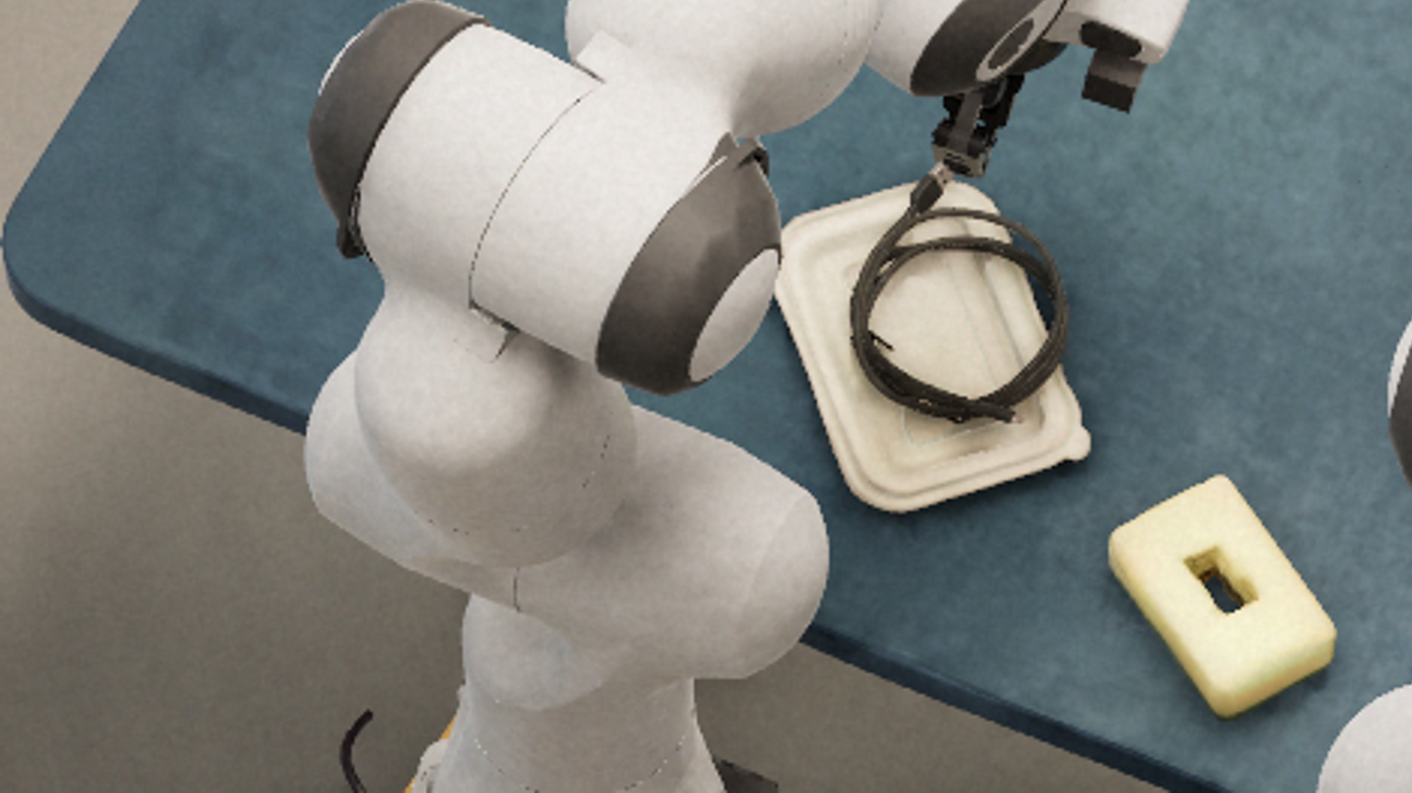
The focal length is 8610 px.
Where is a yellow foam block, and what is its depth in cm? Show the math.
Location: (1218, 539)
Edge pixels: (1156, 506), (1288, 690)
Apparent size = √((1288 - 1156)² + (690 - 506)²) = 226 px
Actual size ≈ 11.7 cm
Distance from the camera = focal length · actual size / apparent size = 8610 · 11.7 / 226 = 445.7 cm
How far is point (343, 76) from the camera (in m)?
3.727
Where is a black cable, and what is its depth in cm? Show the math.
Location: (875, 373)
Edge pixels: (900, 405), (1023, 225)
Apparent size = √((1023 - 900)² + (405 - 225)²) = 218 px
Actual size ≈ 11.8 cm
Distance from the camera = focal length · actual size / apparent size = 8610 · 11.8 / 218 = 466.0 cm
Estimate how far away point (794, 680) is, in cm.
523.2
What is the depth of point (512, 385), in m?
3.753
